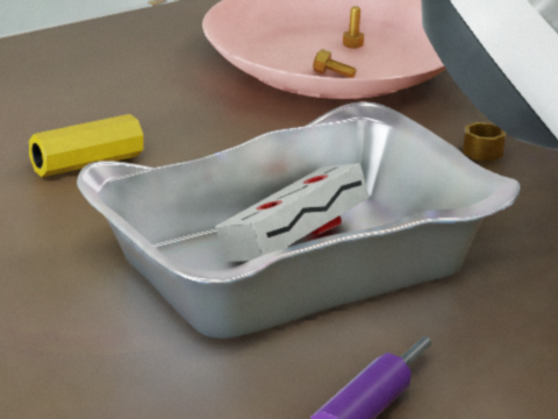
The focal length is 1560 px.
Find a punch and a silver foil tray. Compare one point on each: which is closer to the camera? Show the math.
Punch: at (366, 392), depth ≈ 75.5 cm
Silver foil tray: at (402, 165), depth ≈ 95.7 cm
Comparison: 75.5 < 95.7
Closer to the camera: punch
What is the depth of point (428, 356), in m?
0.82
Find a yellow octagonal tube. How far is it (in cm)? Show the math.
Location: (124, 139)
Edges: (30, 157), (142, 132)
Span in the image = √((142 − 30)² + (157 − 132)²) = 115 px
Real span ≈ 7.4 cm
Distance = focal length × real span ÷ span in the image = 1560 × 7.4 ÷ 115 = 100.4 cm
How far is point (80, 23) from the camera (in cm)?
124.1
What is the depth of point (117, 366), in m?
0.81
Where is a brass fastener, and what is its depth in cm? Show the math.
Location: (352, 37)
Edges: (353, 6), (353, 48)
Span in the image = 48 − 6 = 42 px
Real span ≈ 3.2 cm
Distance = focal length × real span ÷ span in the image = 1560 × 3.2 ÷ 42 = 118.9 cm
